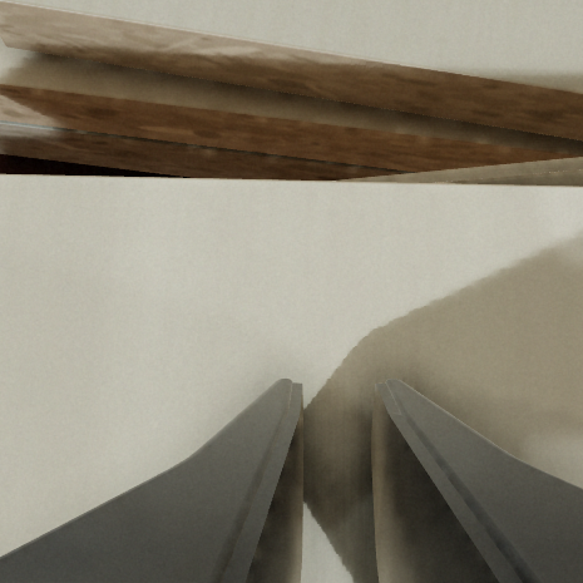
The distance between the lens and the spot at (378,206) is 115 millimetres.
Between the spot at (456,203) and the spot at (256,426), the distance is 51 millimetres.
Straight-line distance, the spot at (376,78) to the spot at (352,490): 109 millimetres.
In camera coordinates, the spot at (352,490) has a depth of 106 millimetres.
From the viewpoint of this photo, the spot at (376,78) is 193 millimetres away.
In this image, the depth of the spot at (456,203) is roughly 115 millimetres.
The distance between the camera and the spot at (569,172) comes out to 134 millimetres.
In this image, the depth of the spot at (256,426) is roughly 74 millimetres.
